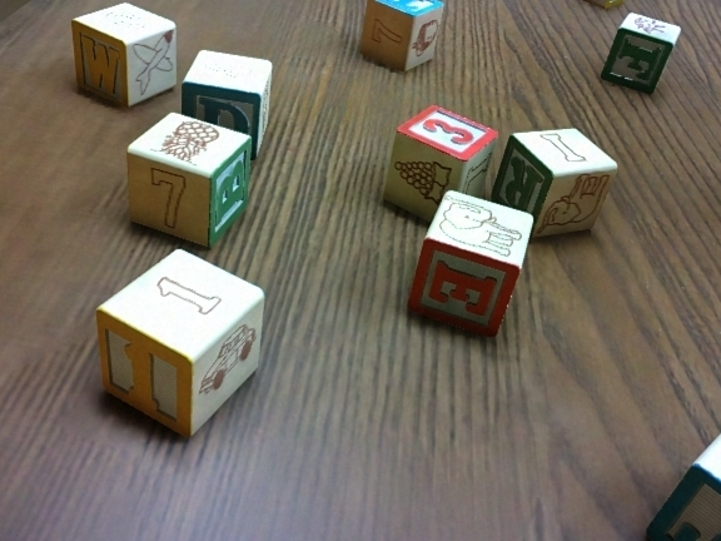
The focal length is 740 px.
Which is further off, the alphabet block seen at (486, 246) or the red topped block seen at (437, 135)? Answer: the red topped block
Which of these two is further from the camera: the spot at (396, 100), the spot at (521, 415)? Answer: the spot at (396, 100)
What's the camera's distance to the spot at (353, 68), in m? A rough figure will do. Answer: about 0.38 m
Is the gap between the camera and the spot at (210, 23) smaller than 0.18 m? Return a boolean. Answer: false
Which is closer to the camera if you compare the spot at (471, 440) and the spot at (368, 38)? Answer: the spot at (471, 440)
